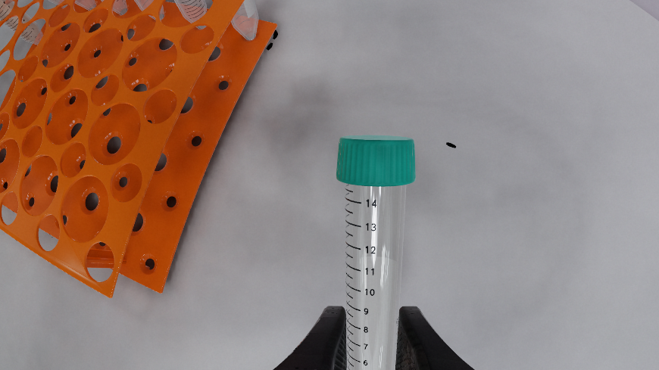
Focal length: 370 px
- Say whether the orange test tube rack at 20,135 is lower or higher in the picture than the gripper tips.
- higher
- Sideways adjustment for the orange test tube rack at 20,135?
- 7.2 inches to the left
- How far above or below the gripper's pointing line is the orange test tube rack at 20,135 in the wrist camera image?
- 2.9 inches up
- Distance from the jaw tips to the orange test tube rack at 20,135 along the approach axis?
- 1.5 inches
